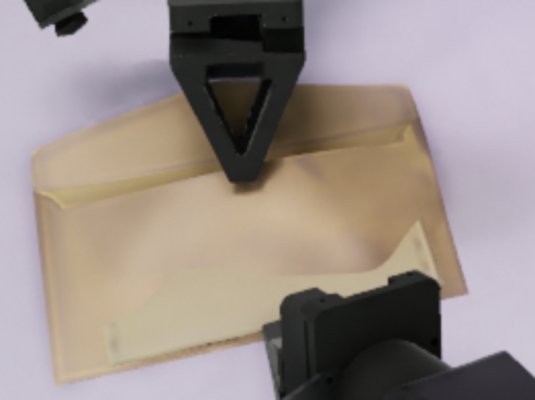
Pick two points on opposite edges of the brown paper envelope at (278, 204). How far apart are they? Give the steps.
Real size ≈ 21.5 cm
Edge pixels: (41, 257), (434, 170)
Apparent size = √((434 − 41)² + (257 − 170)²) = 403 px
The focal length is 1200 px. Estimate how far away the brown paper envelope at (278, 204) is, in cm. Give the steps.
Distance from the camera = focal length × real size ÷ apparent size = 1200 × 21.5 ÷ 403 = 64.0 cm
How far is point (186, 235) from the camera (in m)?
0.633
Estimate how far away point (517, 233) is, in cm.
65.0
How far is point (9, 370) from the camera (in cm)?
60.6
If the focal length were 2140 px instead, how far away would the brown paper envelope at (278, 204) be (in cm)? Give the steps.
Distance from the camera = focal length × real size ÷ apparent size = 2140 × 21.5 ÷ 403 = 114.2 cm
